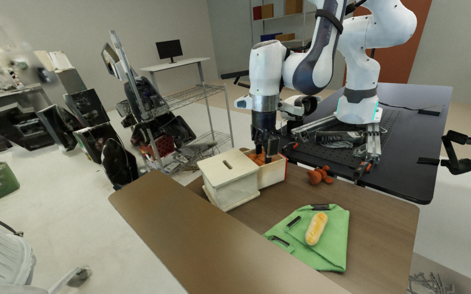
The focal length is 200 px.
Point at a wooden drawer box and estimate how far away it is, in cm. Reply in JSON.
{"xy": [224, 169], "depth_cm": 60.6}
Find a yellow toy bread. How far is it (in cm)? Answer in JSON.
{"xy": [314, 236], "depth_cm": 46.6}
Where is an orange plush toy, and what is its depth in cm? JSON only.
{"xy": [314, 179], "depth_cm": 64.8}
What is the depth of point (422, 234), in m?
1.217
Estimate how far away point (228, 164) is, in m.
0.632
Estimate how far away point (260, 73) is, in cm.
52.3
